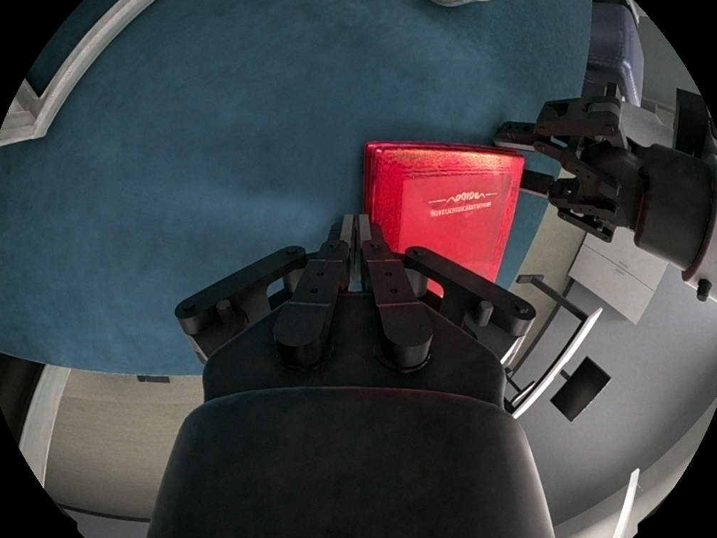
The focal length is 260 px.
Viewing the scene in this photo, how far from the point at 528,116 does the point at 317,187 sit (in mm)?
210

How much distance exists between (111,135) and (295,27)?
0.348ft

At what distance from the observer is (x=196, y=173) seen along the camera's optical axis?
11.0 centimetres

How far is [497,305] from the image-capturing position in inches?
3.09

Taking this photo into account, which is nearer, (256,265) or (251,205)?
(256,265)

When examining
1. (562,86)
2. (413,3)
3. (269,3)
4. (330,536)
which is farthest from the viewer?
(562,86)

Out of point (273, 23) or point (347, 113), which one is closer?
point (273, 23)

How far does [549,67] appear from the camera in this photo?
16.2 centimetres

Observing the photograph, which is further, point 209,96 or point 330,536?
point 209,96

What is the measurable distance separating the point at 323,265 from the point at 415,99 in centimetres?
12.4

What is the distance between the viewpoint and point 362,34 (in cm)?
10.4

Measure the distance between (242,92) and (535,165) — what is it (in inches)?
10.68

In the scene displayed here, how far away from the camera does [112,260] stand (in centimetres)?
10.5

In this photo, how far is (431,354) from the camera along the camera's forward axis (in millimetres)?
64

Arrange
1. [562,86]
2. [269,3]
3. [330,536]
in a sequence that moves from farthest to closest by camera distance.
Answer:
[562,86] > [269,3] > [330,536]

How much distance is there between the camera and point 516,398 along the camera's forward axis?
1379 mm

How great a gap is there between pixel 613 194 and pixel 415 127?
14.0 centimetres

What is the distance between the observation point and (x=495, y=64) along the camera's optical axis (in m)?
0.143

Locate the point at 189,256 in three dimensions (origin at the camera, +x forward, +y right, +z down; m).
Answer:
(0.128, -0.095, -0.007)

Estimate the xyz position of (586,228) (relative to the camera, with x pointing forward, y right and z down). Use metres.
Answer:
(0.172, 0.203, -0.036)

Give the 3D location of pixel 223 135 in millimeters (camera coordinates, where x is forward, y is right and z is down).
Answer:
(107, -66, -65)

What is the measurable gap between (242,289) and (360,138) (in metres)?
0.105

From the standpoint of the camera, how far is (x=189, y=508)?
16 millimetres
